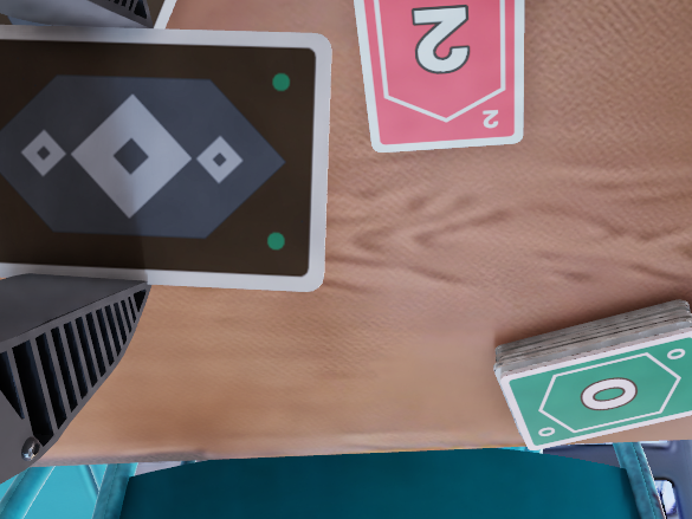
straight-line distance the red card seen at 469,89 to the spot at 356,447 ... 203 mm
depth of the spot at 186,117 ... 173 mm
the spot at 406,393 depth (from camera) ... 376 mm
less depth (the red card seen at 469,89 vs the spot at 238,264) ... the spot at 238,264
